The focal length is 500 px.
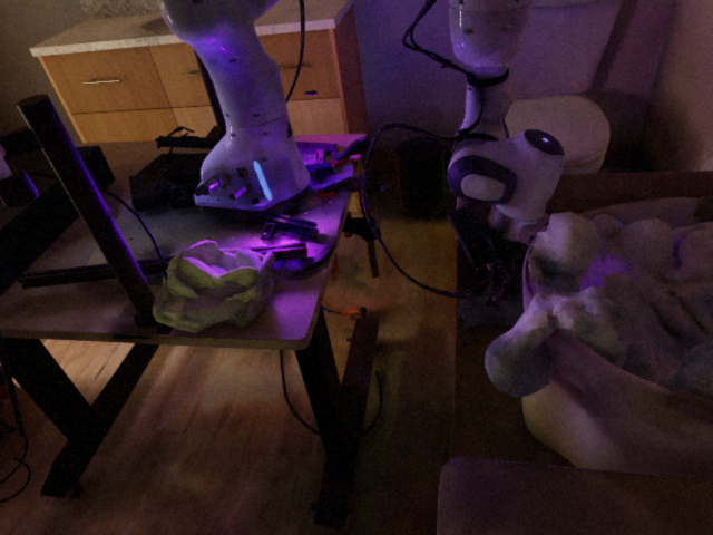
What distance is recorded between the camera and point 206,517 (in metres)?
1.288

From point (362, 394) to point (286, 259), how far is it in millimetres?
699

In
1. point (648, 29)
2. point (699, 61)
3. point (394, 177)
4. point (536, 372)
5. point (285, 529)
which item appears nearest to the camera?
point (536, 372)

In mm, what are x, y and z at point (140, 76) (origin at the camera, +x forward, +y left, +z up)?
(2043, 883, 783)

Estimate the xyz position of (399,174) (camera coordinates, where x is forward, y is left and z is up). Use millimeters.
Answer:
(2136, -184, 399)

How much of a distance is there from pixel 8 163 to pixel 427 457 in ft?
4.031

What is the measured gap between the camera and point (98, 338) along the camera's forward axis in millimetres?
779

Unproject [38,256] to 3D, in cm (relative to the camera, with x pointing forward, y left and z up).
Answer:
(94.2, 60.1, 2.0)

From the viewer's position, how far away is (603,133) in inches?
64.77

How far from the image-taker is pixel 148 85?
206.3cm

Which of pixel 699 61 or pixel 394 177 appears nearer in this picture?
pixel 699 61

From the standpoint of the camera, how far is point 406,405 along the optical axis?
4.833 feet

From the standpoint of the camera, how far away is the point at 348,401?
4.561ft

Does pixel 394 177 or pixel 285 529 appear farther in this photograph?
pixel 394 177

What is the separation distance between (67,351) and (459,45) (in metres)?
1.780

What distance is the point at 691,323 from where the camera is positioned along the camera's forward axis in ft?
2.116

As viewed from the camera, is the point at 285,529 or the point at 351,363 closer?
the point at 285,529

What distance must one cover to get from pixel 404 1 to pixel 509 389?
6.167 ft

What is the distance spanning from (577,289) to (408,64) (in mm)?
1797

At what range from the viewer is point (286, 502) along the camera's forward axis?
1293 millimetres

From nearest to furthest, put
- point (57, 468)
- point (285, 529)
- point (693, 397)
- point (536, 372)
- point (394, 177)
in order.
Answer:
point (693, 397)
point (536, 372)
point (285, 529)
point (57, 468)
point (394, 177)

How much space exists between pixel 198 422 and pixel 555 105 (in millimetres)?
1657

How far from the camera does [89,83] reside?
81.33 inches
